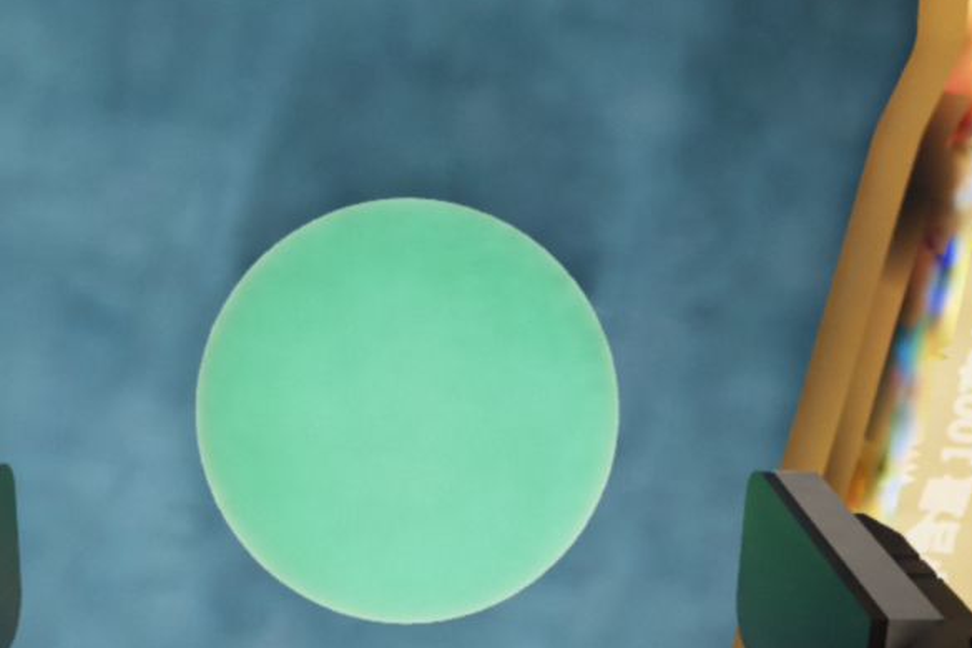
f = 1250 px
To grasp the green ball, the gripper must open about 2 inches.
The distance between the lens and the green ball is 6 inches.
